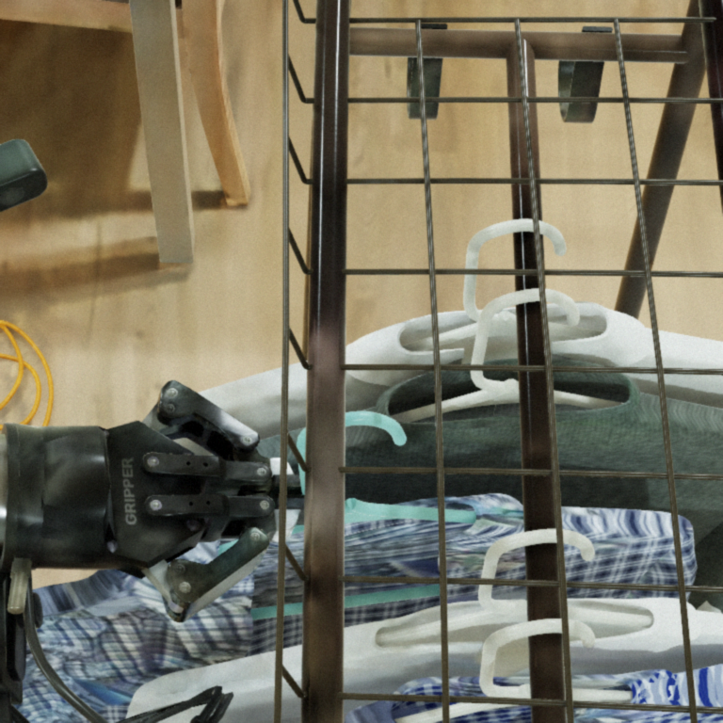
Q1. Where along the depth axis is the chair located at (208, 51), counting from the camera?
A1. 235.6 centimetres

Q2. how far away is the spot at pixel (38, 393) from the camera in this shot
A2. 249.2 centimetres

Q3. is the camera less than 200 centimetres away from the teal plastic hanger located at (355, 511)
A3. Yes

